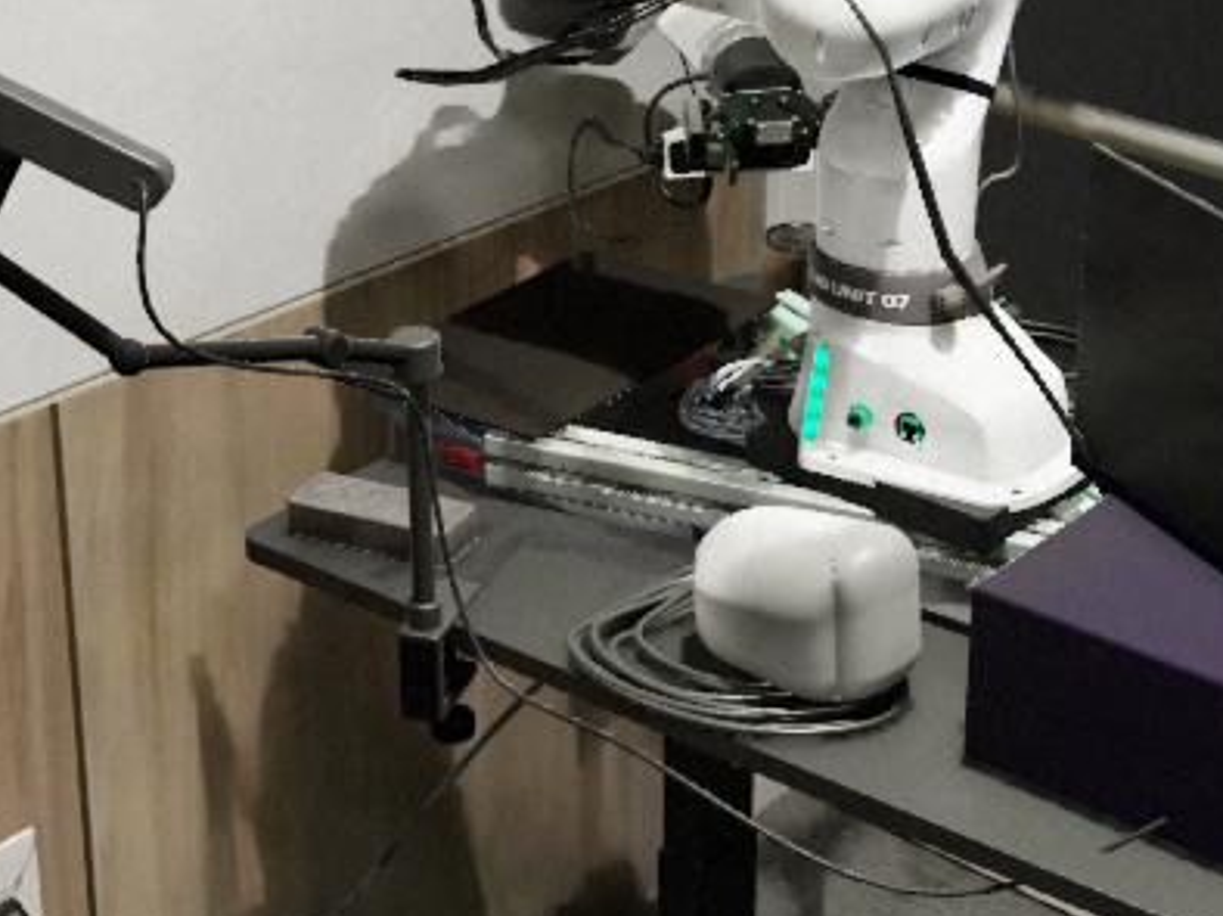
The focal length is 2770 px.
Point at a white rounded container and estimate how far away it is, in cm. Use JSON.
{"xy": [799, 610], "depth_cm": 169.7}
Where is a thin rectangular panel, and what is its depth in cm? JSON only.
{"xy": [572, 361], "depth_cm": 207.7}
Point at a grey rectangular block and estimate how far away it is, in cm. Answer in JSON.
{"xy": [318, 513], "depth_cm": 192.2}
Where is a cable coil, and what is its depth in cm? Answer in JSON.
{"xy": [727, 709], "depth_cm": 172.6}
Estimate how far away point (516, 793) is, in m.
2.904
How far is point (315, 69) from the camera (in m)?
2.378
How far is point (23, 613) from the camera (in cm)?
228.3
